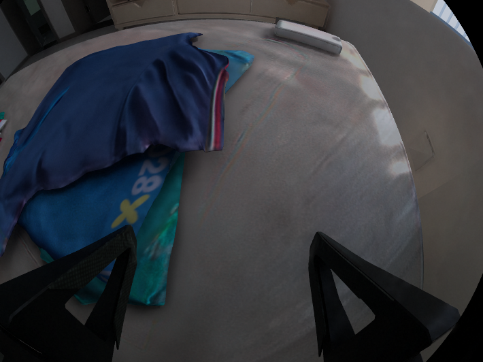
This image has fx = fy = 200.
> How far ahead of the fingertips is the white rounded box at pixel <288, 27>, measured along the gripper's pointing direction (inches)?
14.7 inches.
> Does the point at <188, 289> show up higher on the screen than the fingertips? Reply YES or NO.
NO.
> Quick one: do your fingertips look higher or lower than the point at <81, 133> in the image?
Lower.
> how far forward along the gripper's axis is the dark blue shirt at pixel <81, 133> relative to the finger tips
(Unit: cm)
11.8 centimetres.
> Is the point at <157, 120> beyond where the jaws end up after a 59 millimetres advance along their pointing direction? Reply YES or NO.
YES.
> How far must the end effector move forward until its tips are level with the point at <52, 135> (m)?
0.124 metres.
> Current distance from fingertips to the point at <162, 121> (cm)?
13.9 centimetres.
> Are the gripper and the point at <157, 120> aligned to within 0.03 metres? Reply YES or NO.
NO.
